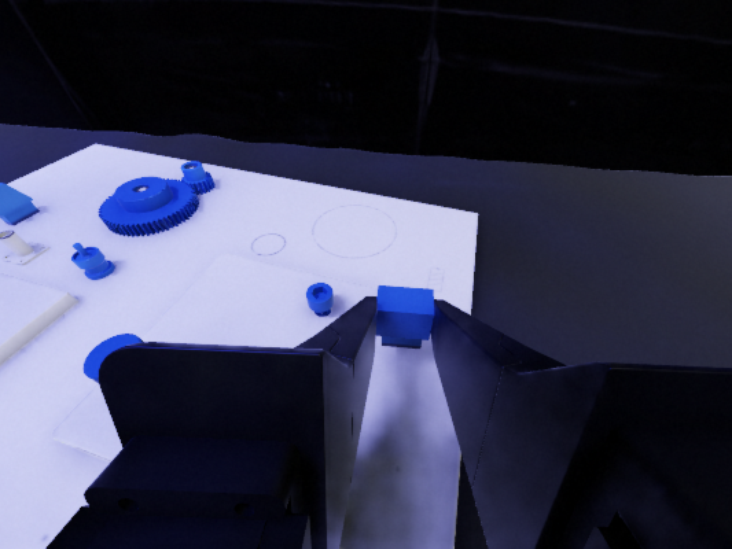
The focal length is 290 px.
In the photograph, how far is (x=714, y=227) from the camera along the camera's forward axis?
23.4cm

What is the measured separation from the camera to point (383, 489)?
3.99 inches

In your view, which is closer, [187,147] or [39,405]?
[39,405]

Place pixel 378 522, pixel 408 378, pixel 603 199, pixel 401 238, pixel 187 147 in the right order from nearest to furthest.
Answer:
1. pixel 378 522
2. pixel 408 378
3. pixel 401 238
4. pixel 603 199
5. pixel 187 147

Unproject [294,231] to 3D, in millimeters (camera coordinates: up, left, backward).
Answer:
(32, 51, -219)

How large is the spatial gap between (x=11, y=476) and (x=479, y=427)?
0.174 metres

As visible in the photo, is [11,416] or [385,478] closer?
[385,478]

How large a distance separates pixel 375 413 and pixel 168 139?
1.201ft

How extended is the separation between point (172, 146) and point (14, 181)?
0.404 feet

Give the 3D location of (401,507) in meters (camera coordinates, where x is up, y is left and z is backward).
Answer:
(-0.078, -0.013, -0.098)

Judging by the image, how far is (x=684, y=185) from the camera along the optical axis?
27.9cm

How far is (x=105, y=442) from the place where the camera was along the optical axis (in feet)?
0.369

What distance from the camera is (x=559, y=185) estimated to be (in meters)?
0.276

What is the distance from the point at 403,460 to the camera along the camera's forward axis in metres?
0.107

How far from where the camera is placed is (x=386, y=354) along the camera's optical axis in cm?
13.6

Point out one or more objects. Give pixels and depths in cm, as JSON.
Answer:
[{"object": "small blue cylinder", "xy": [320, 295], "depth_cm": 14.7}]

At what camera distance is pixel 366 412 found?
0.389ft

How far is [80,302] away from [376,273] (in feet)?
0.561
